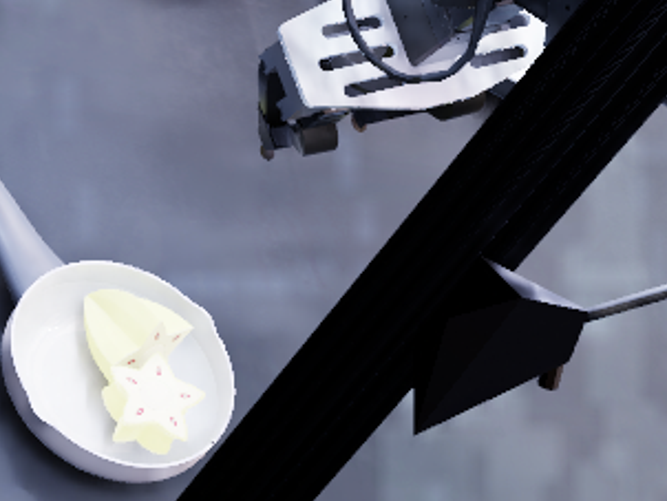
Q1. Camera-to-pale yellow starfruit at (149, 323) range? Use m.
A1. 1.46 meters

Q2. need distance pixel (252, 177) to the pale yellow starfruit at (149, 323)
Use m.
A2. 0.18 meters

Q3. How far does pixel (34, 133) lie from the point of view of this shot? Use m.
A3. 1.56 meters

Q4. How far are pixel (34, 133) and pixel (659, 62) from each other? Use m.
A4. 0.93 meters

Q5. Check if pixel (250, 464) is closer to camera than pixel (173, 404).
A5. Yes

